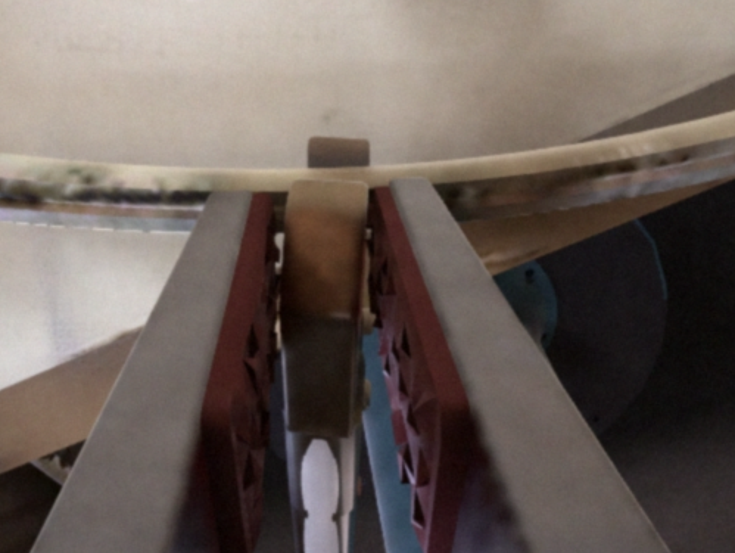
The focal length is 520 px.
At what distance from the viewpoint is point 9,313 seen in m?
0.123

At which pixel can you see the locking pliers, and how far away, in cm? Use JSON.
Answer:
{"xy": [327, 211], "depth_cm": 6.0}

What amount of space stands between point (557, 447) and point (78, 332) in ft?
0.419

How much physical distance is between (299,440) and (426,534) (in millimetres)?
39

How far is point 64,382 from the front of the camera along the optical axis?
14.6 cm

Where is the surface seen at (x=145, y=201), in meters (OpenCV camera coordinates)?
(-0.028, -0.010, 0.064)

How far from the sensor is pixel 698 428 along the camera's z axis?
1.149 metres

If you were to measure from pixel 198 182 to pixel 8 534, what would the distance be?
0.938 metres

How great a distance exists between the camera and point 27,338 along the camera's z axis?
12.8 centimetres

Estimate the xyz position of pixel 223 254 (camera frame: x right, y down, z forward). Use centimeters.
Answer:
(-1.5, -0.2, 5.1)

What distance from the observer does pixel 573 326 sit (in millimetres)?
583

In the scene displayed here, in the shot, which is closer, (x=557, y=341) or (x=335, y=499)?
(x=335, y=499)

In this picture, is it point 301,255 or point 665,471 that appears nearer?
point 301,255

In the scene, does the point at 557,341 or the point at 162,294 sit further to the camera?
the point at 557,341

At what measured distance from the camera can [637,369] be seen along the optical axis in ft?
2.072

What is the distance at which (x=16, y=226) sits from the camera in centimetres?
10.9

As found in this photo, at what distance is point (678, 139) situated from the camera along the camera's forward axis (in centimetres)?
7.4

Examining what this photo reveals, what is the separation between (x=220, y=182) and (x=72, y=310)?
0.271 ft
